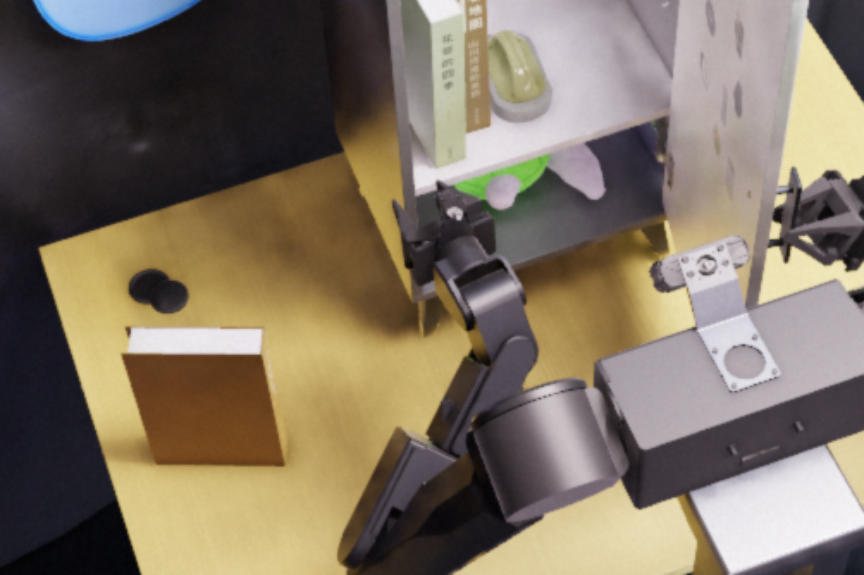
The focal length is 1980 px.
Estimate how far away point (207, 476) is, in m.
2.61
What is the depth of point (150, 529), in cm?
256.6
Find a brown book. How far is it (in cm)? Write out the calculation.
Position in the image: (224, 386)
Edge pixels: (134, 395), (278, 395)
Size in the image = 278 - 134 = 144 px
Actual size ≈ 18.0 cm
Distance = focal length × actual size / size in the image = 1980 × 18.0 / 144 = 247.5 cm
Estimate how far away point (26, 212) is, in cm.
281.4
